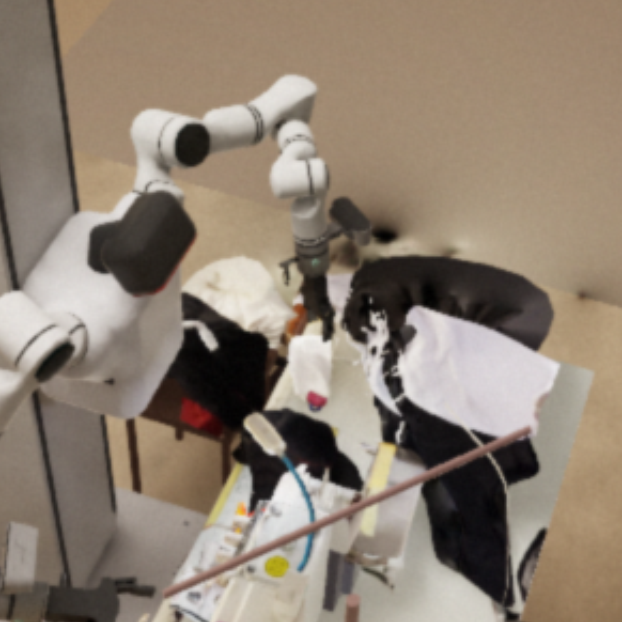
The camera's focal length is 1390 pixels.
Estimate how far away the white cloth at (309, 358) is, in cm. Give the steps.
True span: about 10.1 cm
Edge pixels: (309, 336), (309, 391)
Span in pixels = 391 - 336 = 55 px
Distance = focal length * true span / span in pixels = 1390 * 10.1 / 55 = 255.3 cm
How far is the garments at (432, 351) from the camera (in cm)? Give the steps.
True span: about 36.7 cm
Edge pixels: (346, 335), (555, 375)
Span in pixels = sqrt((555 - 346)^2 + (375 - 335)^2) = 213 px
Distance = focal length * true span / span in pixels = 1390 * 36.7 / 213 = 239.5 cm
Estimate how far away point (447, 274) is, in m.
2.523
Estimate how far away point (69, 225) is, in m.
2.121
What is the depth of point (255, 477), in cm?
230.6
